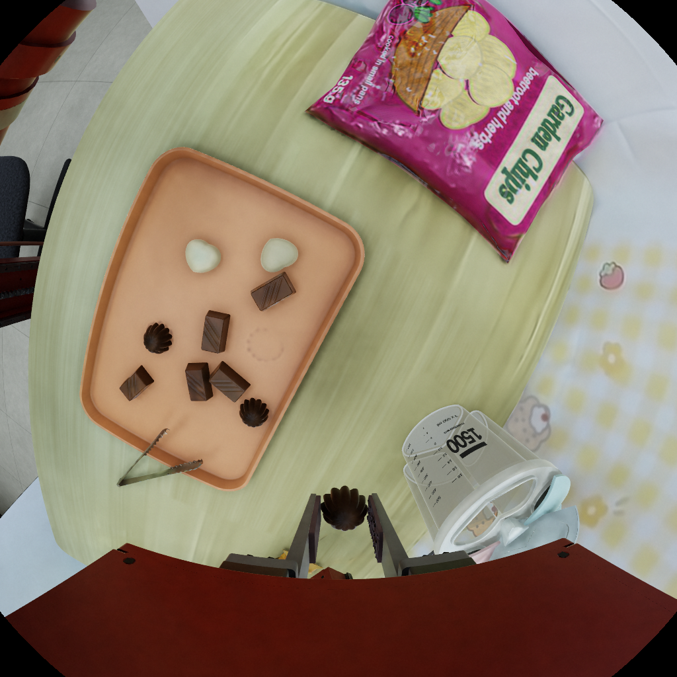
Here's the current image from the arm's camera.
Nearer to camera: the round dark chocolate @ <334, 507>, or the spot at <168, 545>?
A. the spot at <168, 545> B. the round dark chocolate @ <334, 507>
B

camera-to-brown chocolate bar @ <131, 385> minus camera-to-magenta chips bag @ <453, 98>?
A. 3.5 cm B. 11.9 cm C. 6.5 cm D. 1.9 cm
C

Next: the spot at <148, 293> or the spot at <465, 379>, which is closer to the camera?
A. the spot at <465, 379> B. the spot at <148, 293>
B

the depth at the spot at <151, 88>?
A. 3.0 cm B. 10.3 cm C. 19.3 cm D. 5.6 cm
C

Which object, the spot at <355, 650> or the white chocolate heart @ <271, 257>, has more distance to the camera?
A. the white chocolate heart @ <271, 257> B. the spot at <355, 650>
A

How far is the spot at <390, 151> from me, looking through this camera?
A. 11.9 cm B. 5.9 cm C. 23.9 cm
C

